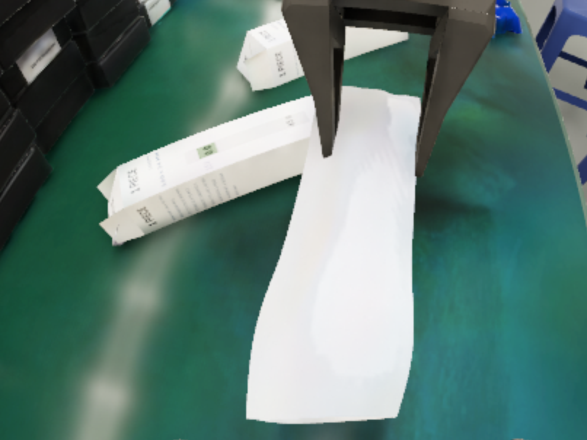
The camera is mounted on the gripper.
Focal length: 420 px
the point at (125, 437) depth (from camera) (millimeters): 220
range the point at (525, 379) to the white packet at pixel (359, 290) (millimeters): 157
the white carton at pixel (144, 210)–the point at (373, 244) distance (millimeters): 183
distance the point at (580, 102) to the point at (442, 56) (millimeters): 1499
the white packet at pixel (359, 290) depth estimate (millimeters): 140
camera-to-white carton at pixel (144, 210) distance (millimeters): 278
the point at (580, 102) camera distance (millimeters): 1226
